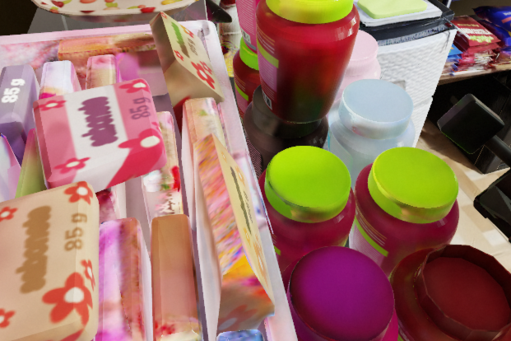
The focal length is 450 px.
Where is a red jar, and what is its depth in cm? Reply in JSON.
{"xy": [469, 338], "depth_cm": 36.2}
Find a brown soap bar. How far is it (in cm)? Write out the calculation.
Pixel: (167, 244)
Edges: (152, 301), (198, 296)
Apparent size = sqrt((198 - 152)**2 + (301 - 296)**2) = 46 px
Physical size ~ 2.3 cm
Depth = focal length * physical size / apparent size = 450 * 2.3 / 46 = 22.5 cm
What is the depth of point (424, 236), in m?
0.449
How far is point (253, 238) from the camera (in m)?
0.220
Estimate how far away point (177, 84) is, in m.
0.321
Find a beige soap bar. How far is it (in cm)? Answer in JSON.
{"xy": [58, 263], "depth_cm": 21.0}
